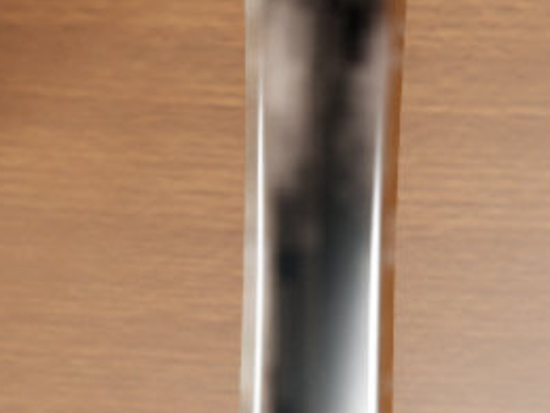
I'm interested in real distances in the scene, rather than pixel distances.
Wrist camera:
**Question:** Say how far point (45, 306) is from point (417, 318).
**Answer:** 46 millimeters.

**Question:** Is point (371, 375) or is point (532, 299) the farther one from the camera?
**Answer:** Point (532, 299).

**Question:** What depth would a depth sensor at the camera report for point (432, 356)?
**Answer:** 185 millimeters.

